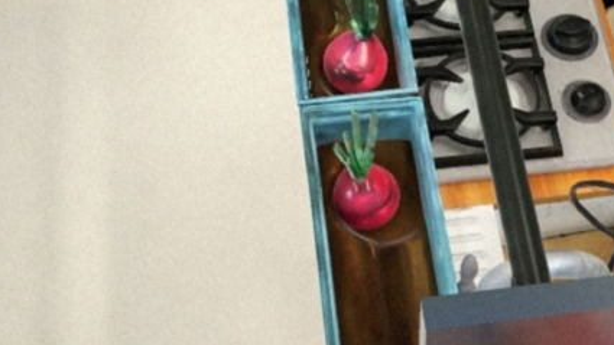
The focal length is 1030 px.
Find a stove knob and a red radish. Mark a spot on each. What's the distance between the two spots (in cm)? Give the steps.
Stove knob: at (565, 33), depth ≈ 103.8 cm
Red radish: at (372, 205), depth ≈ 79.8 cm
Gap across the image ≈ 25.2 cm
Depth gap = 103.8 − 79.8 = 24.0 cm
Distance = √(gap across the image² + depth gap²) = √(25.2² + 24.0²) = 34.8 cm
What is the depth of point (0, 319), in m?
1.522
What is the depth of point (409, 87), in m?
0.844
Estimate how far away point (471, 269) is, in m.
0.833
